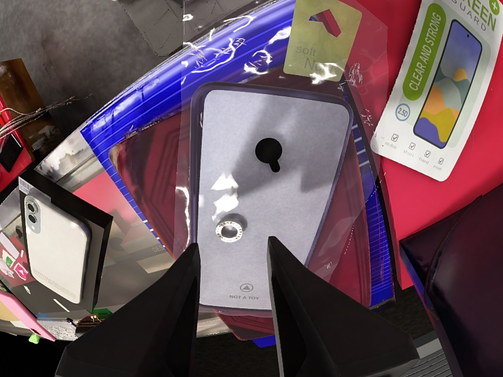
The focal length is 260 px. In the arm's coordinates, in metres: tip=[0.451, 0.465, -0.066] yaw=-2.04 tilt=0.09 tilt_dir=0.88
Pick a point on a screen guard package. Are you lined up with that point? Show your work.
Screen guard package: at (420, 98)
Going straight down, the gripper lands at: (236, 217)
Gap right in the picture ≈ 0.121 m
Gap up in the picture ≈ 0.060 m
Picture right, in the arm's axes = (cos(yaw), sin(yaw)) = (cos(-2.04), sin(-2.04)) = (-0.452, -0.892)
Picture up, in the arm's axes = (-sin(yaw), cos(yaw)) = (0.892, -0.452)
Move = gap right · picture right + gap up · picture up = 0.121 · (-0.452, -0.892) + 0.060 · (0.892, -0.452) = (-0.001, -0.135) m
Goal = tip + move = (0.451, 0.465) + (-0.001, -0.135) = (0.450, 0.330) m
Distance to move = √((-0.001)² + (-0.135)²) = 0.135 m
Lined up (within 0.02 m)? 0.135 ≥ 0.02, so no
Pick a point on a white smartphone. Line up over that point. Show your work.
White smartphone: at (50, 265)
Going straight down, the gripper lands at: (236, 217)
Gap right in the picture ≈ -0.201 m
Gap up in the picture ≈ -0.099 m
Picture right, in the arm's axes = (cos(yaw), sin(yaw)) = (cos(-2.04), sin(-2.04)) = (-0.452, -0.892)
Picture up, in the arm's axes = (-sin(yaw), cos(yaw)) = (0.892, -0.452)
Move = gap right · picture right + gap up · picture up = -0.201 · (-0.452, -0.892) + (-0.099) · (0.892, -0.452) = (0.003, 0.224) m
Goal = tip + move = (0.451, 0.465) + (0.003, 0.224) = (0.454, 0.689) m
Distance to move = √(0.003² + 0.224²) = 0.224 m
Already lined up (within 0.02 m)? 0.224 ≥ 0.02, so no
